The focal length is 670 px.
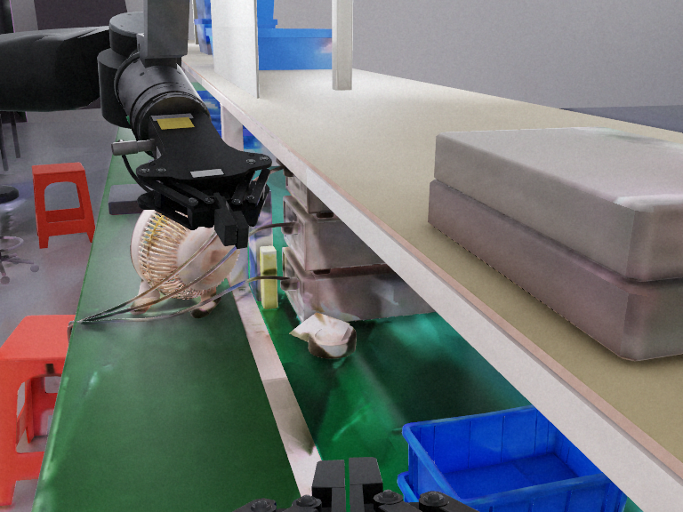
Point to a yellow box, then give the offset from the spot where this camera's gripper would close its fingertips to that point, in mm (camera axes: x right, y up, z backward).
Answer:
(268,252), offset (-141, 68, -1091)

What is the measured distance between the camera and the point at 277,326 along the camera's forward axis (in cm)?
123.8

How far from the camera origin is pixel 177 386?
40.51 inches

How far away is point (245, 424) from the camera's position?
0.931 meters

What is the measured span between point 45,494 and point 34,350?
1.141 m

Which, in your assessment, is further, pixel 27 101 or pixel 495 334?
pixel 27 101

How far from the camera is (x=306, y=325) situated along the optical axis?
117.5cm

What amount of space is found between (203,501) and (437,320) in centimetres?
62.1

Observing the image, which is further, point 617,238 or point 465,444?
point 465,444

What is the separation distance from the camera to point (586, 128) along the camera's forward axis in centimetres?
42.8

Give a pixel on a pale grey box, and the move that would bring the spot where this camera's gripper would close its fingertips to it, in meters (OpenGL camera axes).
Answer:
[557, 189], offset (0.091, 0.090, -0.103)

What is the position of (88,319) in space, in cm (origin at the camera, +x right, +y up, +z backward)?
(-46.8, -11.8, -124.1)

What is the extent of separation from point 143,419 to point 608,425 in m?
0.826

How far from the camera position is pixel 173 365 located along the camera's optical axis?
3.579ft

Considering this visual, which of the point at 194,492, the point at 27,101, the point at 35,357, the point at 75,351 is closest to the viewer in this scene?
the point at 27,101

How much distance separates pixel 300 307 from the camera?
1248 mm

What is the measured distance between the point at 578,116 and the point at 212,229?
653mm

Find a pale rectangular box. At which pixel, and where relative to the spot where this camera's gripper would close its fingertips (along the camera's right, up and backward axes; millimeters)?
(657, 307), offset (113, 44, -59)

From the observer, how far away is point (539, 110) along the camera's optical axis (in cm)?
103.2

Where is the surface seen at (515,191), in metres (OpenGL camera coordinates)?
(0.083, 0.031, -0.321)
